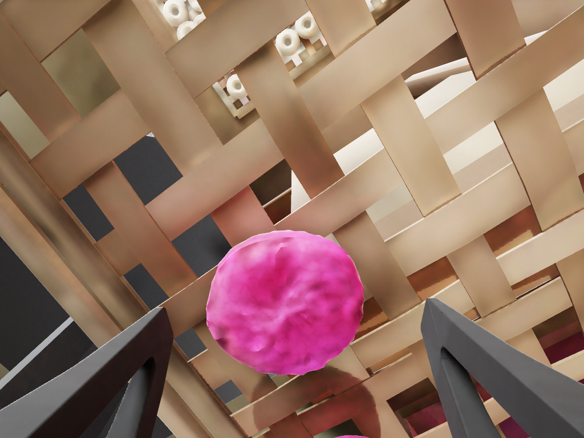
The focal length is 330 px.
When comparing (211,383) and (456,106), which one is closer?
(456,106)

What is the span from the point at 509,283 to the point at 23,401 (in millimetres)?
167

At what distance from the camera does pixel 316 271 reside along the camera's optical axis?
0.114 metres

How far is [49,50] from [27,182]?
0.048 m

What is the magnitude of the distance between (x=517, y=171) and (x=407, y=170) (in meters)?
0.044

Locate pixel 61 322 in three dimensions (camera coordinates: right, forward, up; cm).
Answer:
(-48.5, 69.9, -21.8)

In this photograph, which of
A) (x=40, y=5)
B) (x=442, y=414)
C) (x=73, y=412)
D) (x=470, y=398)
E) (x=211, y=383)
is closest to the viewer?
(x=73, y=412)

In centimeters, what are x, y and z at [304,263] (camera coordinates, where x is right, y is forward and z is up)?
(0.4, 11.3, -1.5)

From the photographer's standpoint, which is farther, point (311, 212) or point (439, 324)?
point (311, 212)

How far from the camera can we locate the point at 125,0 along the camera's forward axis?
0.113 m

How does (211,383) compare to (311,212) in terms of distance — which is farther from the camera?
(211,383)

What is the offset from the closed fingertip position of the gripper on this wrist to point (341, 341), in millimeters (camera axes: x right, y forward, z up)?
(17, 15, -14)

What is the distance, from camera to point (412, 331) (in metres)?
0.151

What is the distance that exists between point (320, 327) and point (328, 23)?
10.8cm

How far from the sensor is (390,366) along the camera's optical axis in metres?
0.158

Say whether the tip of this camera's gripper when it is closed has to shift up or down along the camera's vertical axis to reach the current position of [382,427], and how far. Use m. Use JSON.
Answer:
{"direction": "down", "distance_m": 0.073}

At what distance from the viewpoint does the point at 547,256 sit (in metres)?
0.141

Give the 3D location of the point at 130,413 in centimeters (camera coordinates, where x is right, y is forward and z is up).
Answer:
(-4.4, 9.0, -5.3)

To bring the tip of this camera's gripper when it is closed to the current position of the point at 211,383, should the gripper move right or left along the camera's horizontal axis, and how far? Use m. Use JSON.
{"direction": "left", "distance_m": 0.040}

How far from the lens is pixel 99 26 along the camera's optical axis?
11.5cm

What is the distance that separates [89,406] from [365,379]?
125mm

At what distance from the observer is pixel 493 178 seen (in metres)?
0.132

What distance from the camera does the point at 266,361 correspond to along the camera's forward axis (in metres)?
0.126

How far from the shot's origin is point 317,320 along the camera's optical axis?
0.122 metres

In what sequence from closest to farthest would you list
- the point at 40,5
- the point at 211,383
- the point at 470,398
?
the point at 470,398 < the point at 40,5 < the point at 211,383

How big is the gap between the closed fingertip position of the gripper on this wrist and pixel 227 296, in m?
0.026

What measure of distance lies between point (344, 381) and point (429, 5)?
6.27 inches
